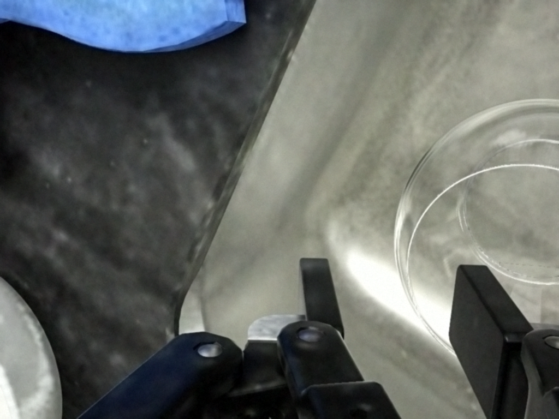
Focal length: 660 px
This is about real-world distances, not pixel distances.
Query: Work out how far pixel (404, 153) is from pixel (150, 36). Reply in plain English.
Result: Straight line: 18.9 cm.
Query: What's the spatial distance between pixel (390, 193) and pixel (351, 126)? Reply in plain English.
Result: My estimate is 5.0 cm.
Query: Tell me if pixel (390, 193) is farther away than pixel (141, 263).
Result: Yep.
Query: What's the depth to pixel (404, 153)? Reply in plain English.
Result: Looks like 35.8 cm.
